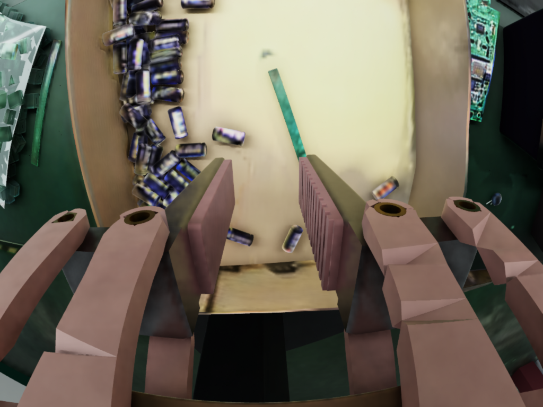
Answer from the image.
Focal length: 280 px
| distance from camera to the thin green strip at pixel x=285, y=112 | 15 centimeters. |
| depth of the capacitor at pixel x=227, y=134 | 15 centimeters. |
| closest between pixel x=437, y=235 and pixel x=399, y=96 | Pixel x=437, y=235. |
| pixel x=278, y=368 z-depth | 47 centimeters. |
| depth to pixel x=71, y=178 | 17 centimeters. |
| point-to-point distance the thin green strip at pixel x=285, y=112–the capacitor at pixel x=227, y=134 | 4 centimeters. |
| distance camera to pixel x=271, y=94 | 15 centimeters. |
